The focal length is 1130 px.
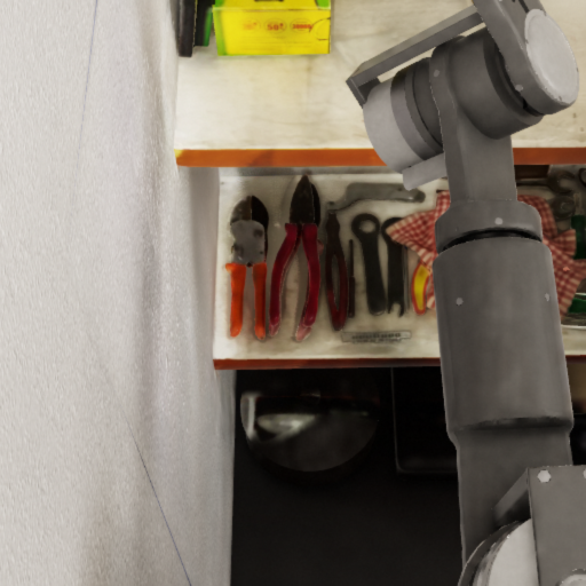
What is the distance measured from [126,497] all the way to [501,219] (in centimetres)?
31.7

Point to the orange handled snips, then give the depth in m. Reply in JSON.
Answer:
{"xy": [243, 248], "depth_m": 1.435}

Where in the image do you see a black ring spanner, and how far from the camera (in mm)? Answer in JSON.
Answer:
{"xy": [379, 301], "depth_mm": 1400}

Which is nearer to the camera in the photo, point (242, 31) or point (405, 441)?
point (242, 31)

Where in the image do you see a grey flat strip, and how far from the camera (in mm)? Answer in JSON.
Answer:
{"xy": [403, 335], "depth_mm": 1377}

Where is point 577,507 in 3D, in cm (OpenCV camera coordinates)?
(14.5, 10.9, 57.5)

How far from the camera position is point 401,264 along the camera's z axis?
4.679 ft

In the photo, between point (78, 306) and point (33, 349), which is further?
point (78, 306)

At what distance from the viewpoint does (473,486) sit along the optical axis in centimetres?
71.7

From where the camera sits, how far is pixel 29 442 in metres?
0.519

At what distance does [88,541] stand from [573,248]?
906 mm

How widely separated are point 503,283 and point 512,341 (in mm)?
40

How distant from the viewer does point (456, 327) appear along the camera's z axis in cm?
73.9

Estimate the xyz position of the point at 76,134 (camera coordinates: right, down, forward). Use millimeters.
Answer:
(-121, -89, 631)

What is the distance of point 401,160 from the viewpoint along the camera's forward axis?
845 mm

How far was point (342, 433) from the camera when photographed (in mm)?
1583

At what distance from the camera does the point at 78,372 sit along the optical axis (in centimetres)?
62.7

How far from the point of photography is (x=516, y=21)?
75.5cm

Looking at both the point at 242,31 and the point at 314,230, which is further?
the point at 314,230

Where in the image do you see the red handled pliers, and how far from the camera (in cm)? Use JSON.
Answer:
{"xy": [301, 200], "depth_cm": 143.5}

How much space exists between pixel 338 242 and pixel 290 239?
0.239 feet
